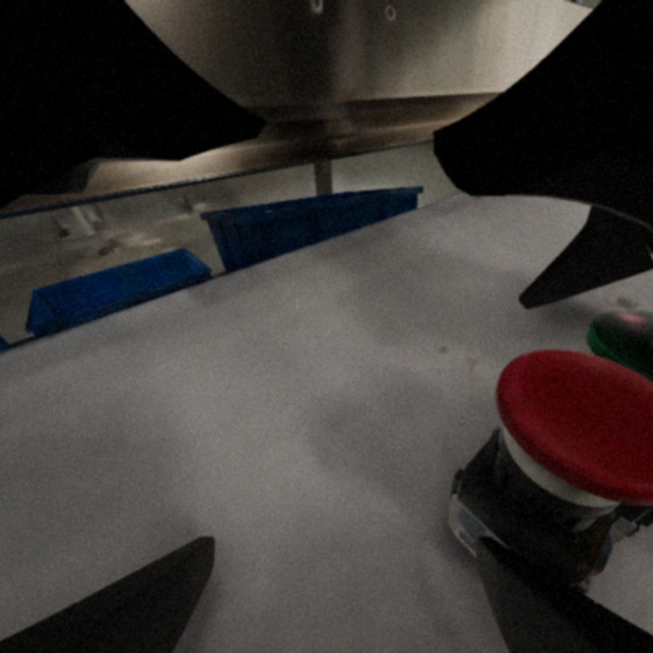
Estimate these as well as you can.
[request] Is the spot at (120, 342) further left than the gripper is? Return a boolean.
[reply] True
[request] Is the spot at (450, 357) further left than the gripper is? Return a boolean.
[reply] False
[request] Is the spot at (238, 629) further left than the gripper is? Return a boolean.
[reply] True
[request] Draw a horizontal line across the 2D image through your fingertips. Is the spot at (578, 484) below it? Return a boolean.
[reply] False.
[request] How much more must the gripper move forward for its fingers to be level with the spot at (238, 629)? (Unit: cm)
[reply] About 0.5 cm.
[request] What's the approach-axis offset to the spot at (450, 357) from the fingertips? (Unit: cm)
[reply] 8.9 cm ahead.
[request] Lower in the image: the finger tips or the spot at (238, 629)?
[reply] In the image, the spot at (238, 629) appears lower than the finger tips.
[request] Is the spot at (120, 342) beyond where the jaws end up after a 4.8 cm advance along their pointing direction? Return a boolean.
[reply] True
